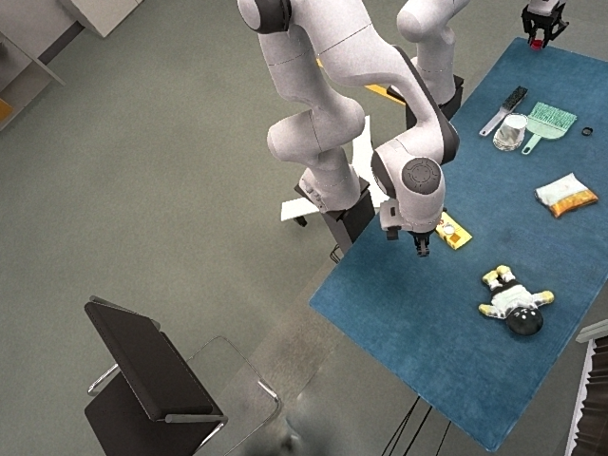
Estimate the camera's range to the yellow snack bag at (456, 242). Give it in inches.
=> Roughly 41.8 in
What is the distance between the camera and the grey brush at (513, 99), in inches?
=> Roughly 46.3 in
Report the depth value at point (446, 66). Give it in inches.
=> Roughly 44.8 in
